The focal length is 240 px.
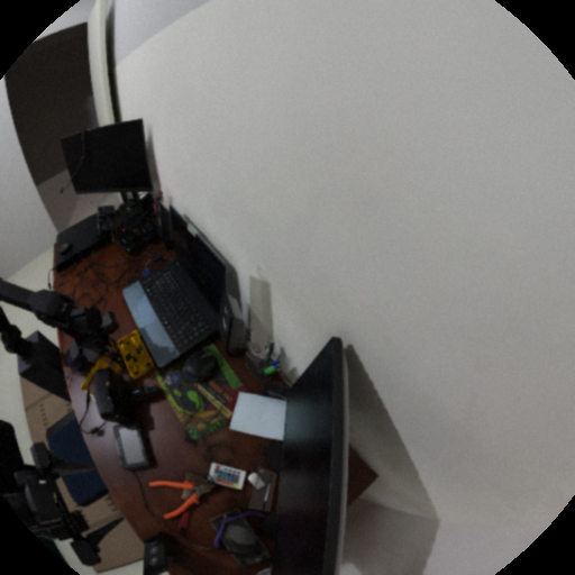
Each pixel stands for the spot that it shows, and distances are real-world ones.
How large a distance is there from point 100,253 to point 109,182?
0.307m

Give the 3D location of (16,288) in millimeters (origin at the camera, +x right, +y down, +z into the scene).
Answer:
(-626, 1, 310)

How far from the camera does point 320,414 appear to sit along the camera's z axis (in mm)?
284

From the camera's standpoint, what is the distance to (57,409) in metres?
0.935

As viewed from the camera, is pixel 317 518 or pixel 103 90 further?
pixel 103 90

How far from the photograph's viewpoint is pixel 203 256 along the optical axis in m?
0.597

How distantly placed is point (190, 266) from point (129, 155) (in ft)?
1.694

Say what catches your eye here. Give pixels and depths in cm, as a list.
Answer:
- black speaker [233, 338]: 58.5 cm
- mouse mat [212, 386]: 58.8 cm
- black monitor [322, 445]: 24.8 cm
- black game console [64, 261]: 73.2 cm
- laptop [191, 304]: 70.6 cm

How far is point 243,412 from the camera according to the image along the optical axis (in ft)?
1.797

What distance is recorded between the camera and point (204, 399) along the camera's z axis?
0.564 meters

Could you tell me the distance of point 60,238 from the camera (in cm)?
80.6

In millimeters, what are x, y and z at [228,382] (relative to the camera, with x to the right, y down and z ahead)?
(-156, 252, 602)

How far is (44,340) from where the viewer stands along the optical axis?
23.32 inches

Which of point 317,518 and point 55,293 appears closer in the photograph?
point 317,518

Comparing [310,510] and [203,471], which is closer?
[310,510]

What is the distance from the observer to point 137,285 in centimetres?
72.9

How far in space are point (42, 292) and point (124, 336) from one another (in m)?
0.317

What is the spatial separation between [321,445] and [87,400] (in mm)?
671
